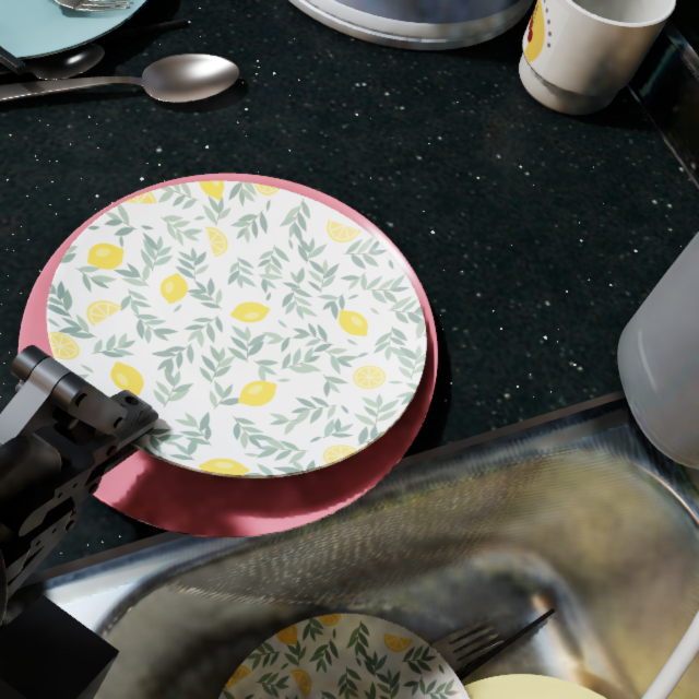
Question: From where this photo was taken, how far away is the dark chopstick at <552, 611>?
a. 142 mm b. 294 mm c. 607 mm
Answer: c

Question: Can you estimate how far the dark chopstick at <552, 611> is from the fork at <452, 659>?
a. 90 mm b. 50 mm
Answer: a

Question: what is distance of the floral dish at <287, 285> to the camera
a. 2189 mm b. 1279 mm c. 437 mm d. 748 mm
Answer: c

